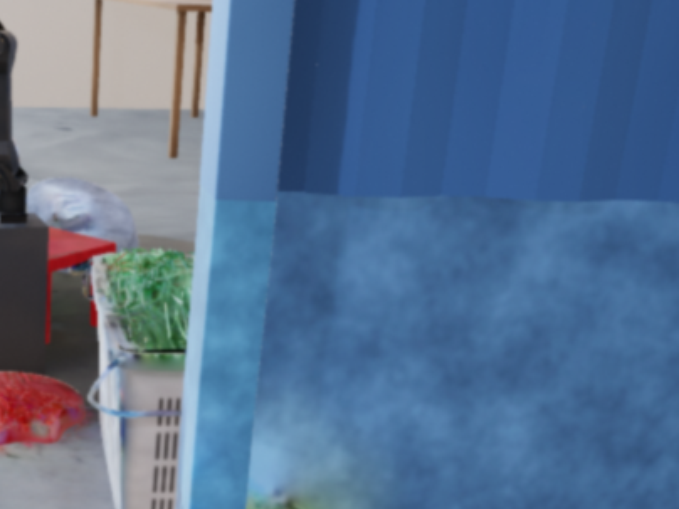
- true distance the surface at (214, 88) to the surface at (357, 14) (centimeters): 19
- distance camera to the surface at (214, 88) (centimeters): 131
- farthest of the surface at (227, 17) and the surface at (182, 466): surface at (182, 466)
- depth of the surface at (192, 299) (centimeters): 141
